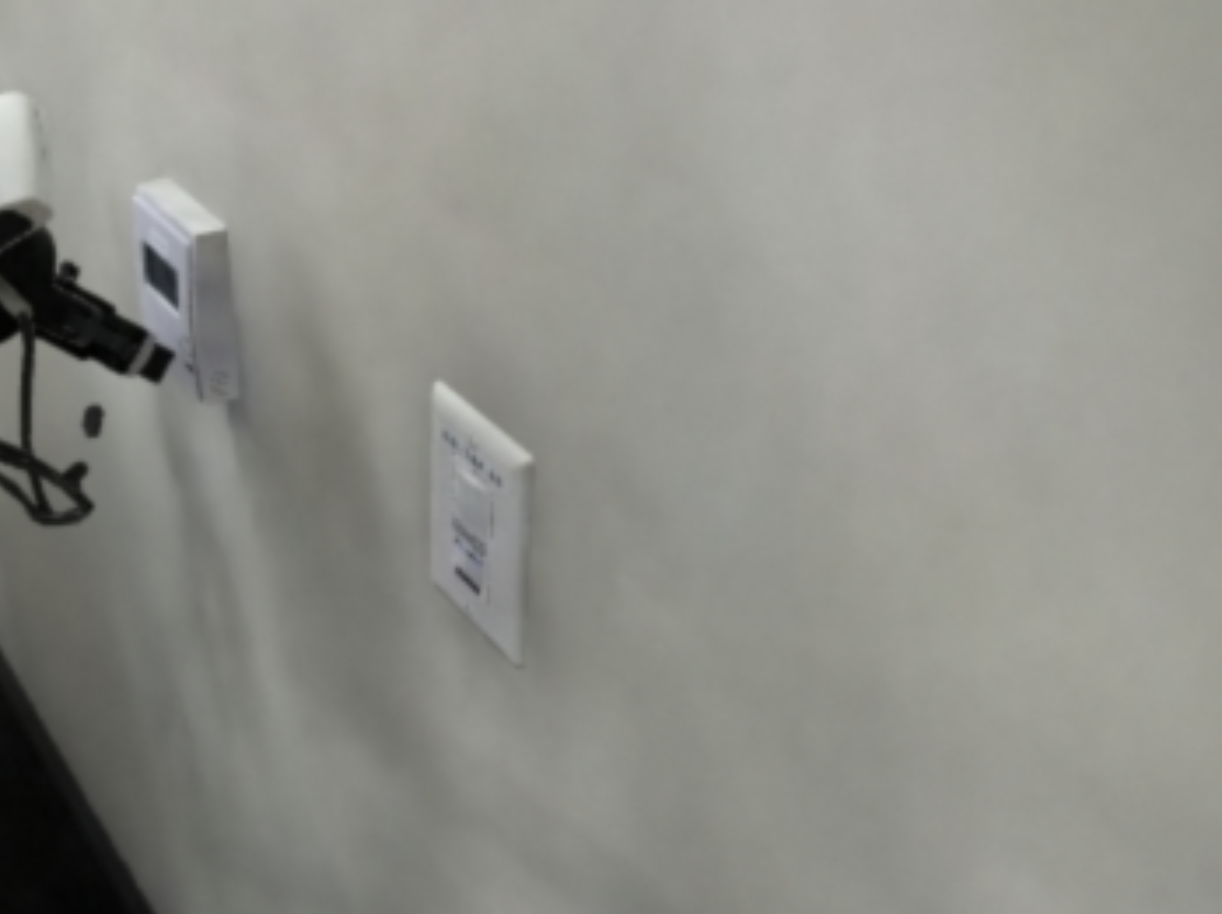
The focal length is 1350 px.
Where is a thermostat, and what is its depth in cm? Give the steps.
Pixel: (201, 288)
Opposite edges: (176, 186), (195, 399)
Size in the image = sqrt((195 - 176)**2 + (399 - 186)**2) = 214 px
True size ~ 12.7 cm
Depth = focal length * true size / size in the image = 1350 * 12.7 / 214 = 80.1 cm
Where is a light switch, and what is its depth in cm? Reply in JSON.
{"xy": [463, 467], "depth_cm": 61.1}
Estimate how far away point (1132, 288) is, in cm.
32.3
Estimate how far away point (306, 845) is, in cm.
100.2
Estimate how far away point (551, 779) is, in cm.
64.7
